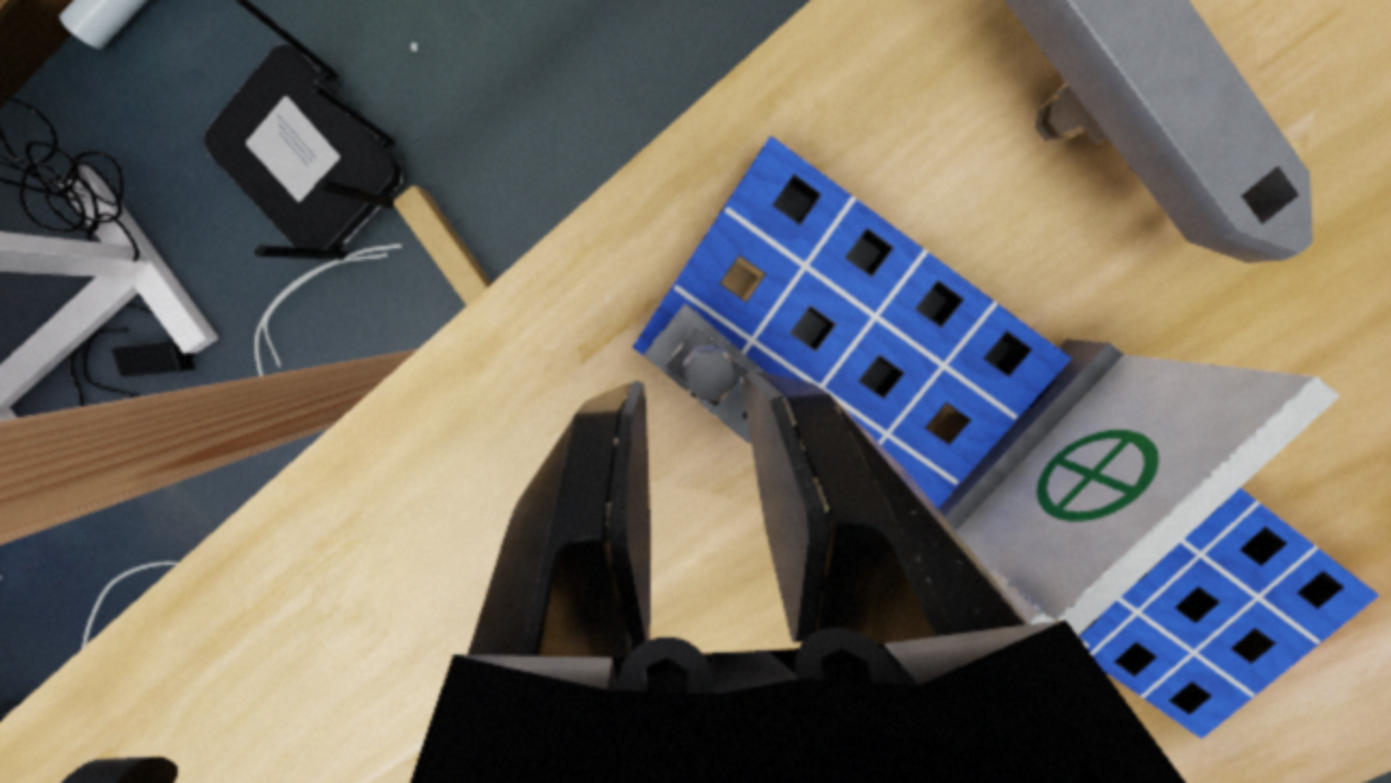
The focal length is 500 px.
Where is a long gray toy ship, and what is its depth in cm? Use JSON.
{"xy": [1130, 5], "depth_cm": 9.2}
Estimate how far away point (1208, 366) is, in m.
0.102
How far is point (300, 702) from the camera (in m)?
0.178
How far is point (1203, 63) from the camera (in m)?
0.094
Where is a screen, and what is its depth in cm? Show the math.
Position in the image: (1126, 450)
Endpoints: (1059, 372), (1198, 524)
Size in pixels = √((1198 − 1059)² + (524 − 372)²) = 206 px
Actual size ≈ 4.7 cm
Depth = focal length × actual size ÷ size in pixels = 500 × 4.7 ÷ 206 = 11.4 cm
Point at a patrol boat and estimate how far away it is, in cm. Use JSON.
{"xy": [681, 356], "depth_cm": 11.4}
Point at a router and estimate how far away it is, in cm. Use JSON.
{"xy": [274, 120], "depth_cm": 72.0}
